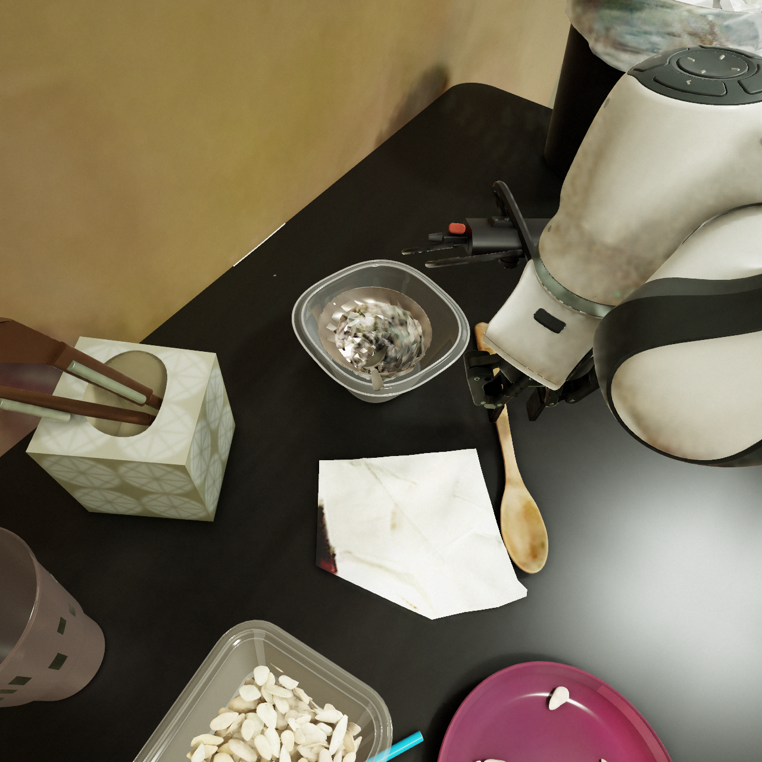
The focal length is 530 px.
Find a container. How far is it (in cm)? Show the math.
Position in the image: (372, 319)
Endpoints: (328, 303), (421, 359)
Span in the image = √((421 - 328)² + (359 - 303)²) = 109 px
Actual span ≈ 11.9 cm
Depth = focal length × actual span / span in the image = 530 × 11.9 / 109 = 57.9 cm
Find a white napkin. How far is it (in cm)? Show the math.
Position in the image: (375, 543)
Endpoints: (316, 544), (499, 530)
Span in the image = √((499 - 316)² + (544 - 530)²) = 184 px
Actual span ≈ 17.4 cm
Depth = focal length × actual span / span in the image = 530 × 17.4 / 184 = 50.1 cm
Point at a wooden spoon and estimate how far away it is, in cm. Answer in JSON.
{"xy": [531, 543], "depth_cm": 51.0}
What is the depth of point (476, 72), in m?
1.108
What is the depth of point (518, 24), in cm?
118.2
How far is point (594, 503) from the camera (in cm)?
54.5
